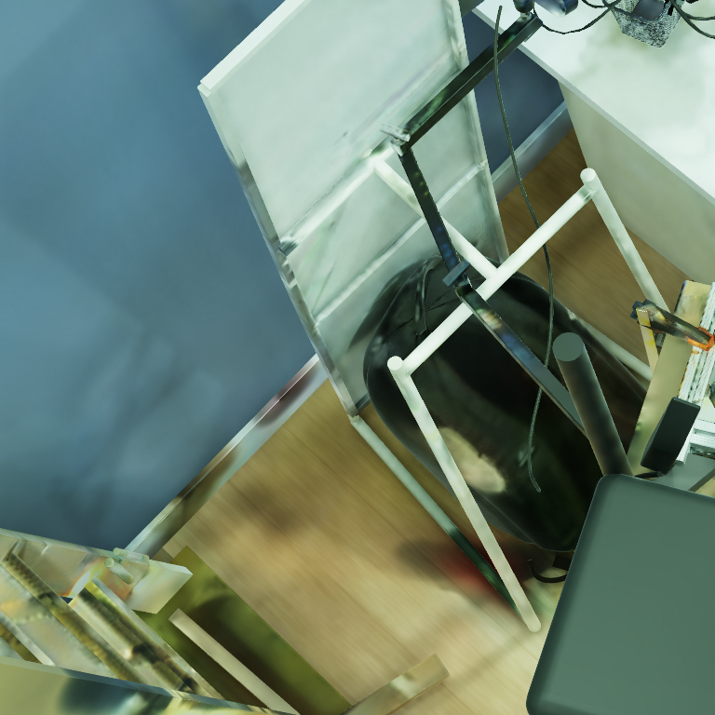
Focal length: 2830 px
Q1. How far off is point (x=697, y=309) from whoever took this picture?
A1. 401 centimeters.

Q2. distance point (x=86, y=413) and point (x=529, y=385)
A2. 70 centimeters.

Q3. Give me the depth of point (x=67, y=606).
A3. 429 centimeters.

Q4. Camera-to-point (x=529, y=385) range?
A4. 451 centimeters.

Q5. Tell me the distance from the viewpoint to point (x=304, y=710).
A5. 473 centimeters.

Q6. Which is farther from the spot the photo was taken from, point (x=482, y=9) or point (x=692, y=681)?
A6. Point (x=482, y=9).

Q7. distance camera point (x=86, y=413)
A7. 443 centimeters.

